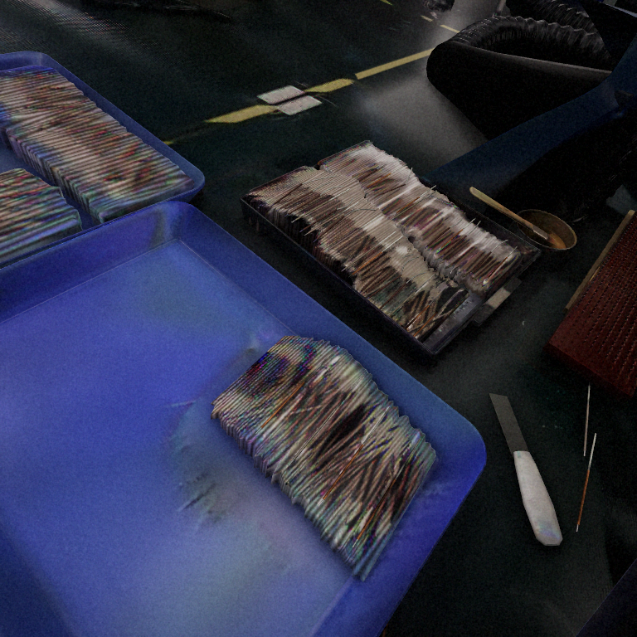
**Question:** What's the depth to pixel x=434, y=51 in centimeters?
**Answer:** 75.2

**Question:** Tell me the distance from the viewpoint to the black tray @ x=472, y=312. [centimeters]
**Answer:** 41.8

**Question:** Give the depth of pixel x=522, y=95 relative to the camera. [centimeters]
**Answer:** 53.6

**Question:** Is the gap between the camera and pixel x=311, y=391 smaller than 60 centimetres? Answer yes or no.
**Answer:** Yes.

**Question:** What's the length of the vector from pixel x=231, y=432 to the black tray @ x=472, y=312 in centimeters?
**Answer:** 25.5

